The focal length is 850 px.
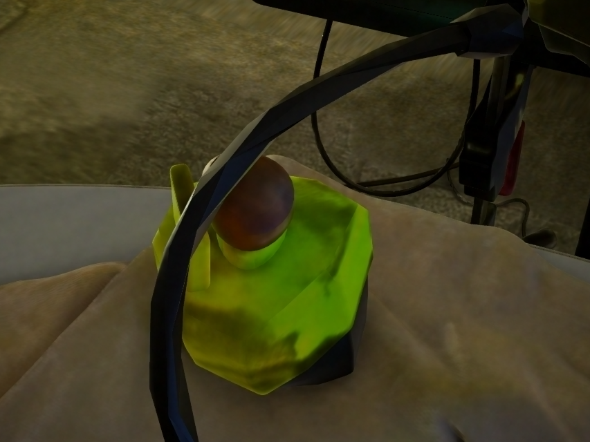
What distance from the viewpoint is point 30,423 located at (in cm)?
33.2

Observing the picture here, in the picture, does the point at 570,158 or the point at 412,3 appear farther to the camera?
the point at 570,158

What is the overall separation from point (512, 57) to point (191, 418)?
0.432m

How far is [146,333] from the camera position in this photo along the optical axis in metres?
0.358

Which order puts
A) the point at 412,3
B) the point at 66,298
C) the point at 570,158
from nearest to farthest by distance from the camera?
the point at 66,298, the point at 412,3, the point at 570,158

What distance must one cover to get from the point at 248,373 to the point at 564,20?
0.174 metres

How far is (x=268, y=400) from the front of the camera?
34.0cm

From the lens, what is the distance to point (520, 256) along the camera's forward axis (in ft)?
1.279

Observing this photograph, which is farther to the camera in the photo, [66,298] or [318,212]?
[66,298]

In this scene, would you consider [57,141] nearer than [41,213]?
No

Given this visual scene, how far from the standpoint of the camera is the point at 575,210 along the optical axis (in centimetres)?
144.1

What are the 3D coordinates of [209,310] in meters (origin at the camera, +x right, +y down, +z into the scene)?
(-0.030, 0.031, 0.299)

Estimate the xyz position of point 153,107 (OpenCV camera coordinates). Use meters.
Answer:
(-0.284, -0.228, 1.702)

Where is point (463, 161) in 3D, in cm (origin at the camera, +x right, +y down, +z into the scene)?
(10.3, -3.7, 52.5)

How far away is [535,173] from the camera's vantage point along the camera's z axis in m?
1.513

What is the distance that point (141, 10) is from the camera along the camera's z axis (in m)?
1.980

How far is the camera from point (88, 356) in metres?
0.353

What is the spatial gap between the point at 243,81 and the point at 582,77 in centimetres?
67.9

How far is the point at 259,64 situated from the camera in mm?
1795

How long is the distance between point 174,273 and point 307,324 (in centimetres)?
18.1

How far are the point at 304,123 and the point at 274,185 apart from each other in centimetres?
136.0

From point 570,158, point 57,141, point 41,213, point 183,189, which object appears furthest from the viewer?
point 57,141

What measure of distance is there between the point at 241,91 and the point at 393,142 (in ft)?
1.125
